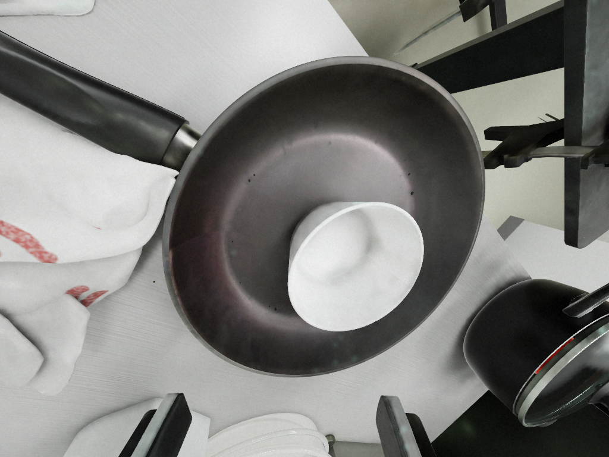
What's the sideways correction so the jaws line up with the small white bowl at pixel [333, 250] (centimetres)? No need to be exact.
4 centimetres to the right.

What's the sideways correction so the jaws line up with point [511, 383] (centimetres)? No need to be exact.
34 centimetres to the right.

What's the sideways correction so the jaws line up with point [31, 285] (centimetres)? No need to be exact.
18 centimetres to the left.

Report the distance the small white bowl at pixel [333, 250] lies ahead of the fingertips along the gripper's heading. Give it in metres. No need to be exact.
Roughly 0.14 metres.

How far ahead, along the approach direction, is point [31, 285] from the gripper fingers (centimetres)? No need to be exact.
Roughly 4 centimetres.

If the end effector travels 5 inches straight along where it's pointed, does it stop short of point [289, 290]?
No.

